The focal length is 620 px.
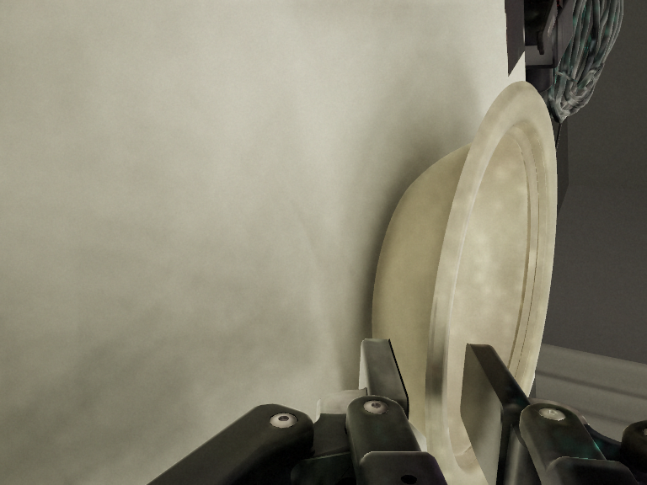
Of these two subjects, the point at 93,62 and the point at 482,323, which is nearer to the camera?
the point at 93,62

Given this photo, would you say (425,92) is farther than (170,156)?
Yes

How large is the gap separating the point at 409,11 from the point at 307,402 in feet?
0.445

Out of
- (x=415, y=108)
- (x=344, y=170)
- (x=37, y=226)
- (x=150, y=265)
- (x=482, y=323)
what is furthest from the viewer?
(x=482, y=323)

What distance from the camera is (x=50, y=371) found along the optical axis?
0.353 feet

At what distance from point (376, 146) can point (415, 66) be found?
0.132 ft

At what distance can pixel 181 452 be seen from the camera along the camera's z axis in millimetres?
140

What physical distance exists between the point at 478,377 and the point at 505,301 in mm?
149

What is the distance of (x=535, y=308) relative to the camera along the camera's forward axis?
0.293m

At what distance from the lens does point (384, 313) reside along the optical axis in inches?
8.12

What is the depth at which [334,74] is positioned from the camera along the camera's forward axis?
176 mm

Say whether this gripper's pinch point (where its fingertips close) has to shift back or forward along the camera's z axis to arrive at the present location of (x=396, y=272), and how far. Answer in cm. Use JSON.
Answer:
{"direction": "forward", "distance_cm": 3.2}

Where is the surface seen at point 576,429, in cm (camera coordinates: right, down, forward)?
(4.8, 3.6, 11.8)

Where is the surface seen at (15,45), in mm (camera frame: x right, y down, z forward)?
(-47, -30, 95)

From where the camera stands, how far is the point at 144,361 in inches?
4.98

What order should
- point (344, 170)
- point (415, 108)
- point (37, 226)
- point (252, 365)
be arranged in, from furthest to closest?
point (415, 108) → point (344, 170) → point (252, 365) → point (37, 226)

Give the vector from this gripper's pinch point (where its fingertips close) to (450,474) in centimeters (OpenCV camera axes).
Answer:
(1.2, 3.6, 2.3)

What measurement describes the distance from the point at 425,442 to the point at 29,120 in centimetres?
23.7

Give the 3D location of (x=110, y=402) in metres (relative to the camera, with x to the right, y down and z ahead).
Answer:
(-0.041, 0.031, 0.120)

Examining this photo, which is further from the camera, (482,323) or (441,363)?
(482,323)

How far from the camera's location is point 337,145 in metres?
0.183

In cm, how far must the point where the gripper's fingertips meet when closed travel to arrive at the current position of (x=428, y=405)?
1.0

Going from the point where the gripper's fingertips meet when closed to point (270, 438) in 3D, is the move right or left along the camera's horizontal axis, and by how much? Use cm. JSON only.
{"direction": "left", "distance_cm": 3.7}

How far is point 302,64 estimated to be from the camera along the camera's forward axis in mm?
162

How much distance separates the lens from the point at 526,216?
283 millimetres

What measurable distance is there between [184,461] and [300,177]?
0.283ft

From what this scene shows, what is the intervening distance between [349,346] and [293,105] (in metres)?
0.085
